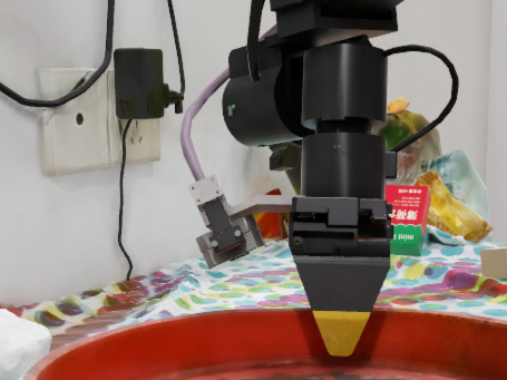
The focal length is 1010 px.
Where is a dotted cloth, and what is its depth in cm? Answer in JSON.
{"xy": [435, 242], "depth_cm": 112.0}
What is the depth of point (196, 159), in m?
0.685
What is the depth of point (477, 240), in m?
1.189
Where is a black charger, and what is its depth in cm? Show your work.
Pixel: (140, 85)
Endpoints: (138, 48), (140, 119)
Size in the image = √((140 - 138)² + (119 - 48)²) = 71 px
True size ≈ 6.1 cm
Distance = focal length · true size / size in the image = 1010 · 6.1 / 71 = 86.8 cm
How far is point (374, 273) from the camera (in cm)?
61.9
